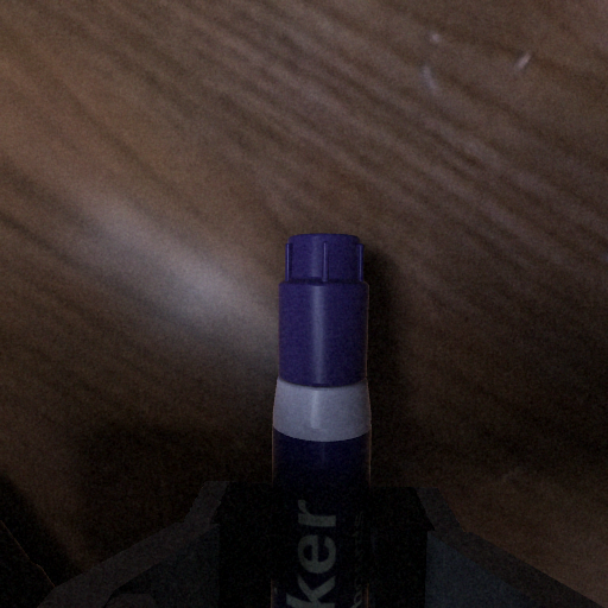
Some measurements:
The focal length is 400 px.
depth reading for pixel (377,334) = 4.0 inches
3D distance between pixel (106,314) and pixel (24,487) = 2.1 inches
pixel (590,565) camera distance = 4.1 inches
